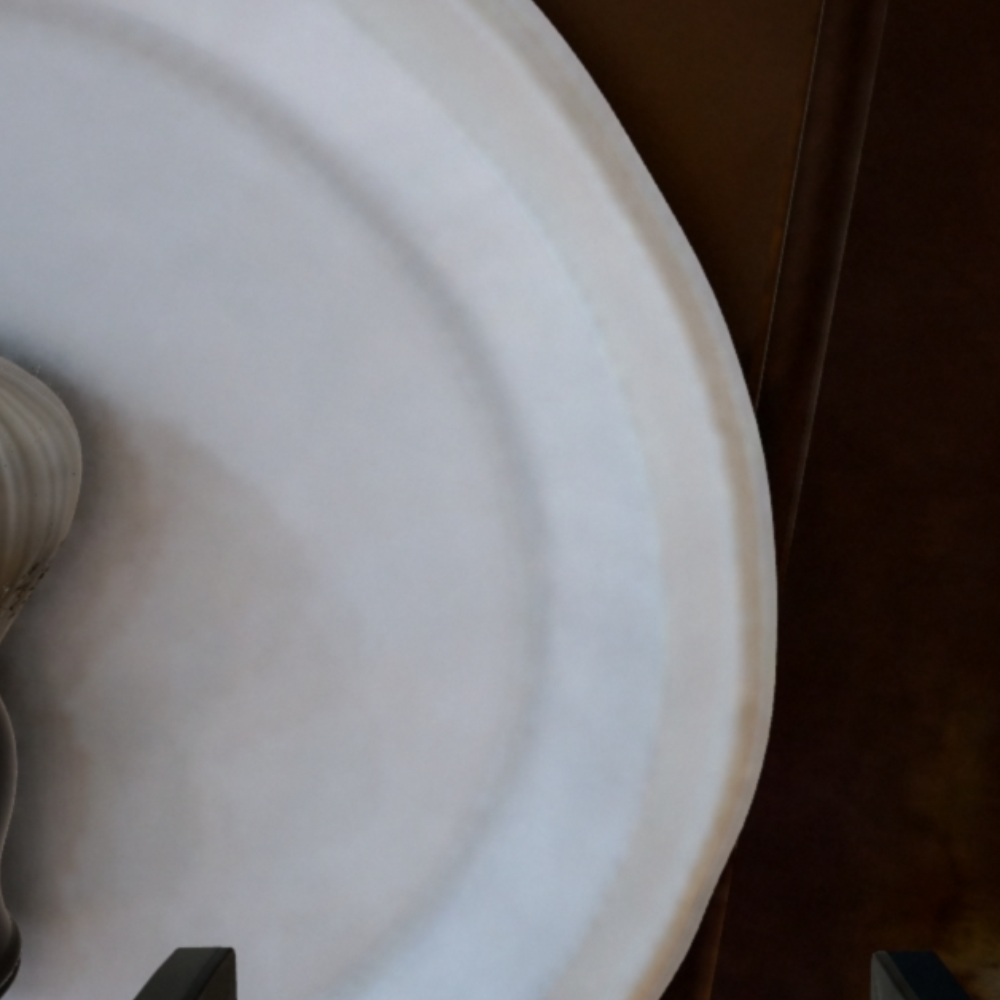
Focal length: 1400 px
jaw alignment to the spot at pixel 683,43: 0.7 inches to the right, 5.1 inches up
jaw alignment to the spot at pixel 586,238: 0.2 inches to the right, 3.9 inches up
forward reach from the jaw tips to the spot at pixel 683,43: 1.5 inches
